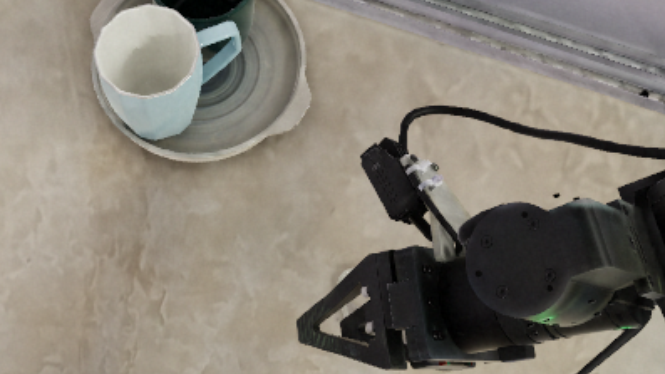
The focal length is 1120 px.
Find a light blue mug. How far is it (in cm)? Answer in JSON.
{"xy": [163, 64], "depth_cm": 96.1}
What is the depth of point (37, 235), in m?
0.936
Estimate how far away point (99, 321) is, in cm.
90.4
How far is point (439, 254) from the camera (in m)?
0.656
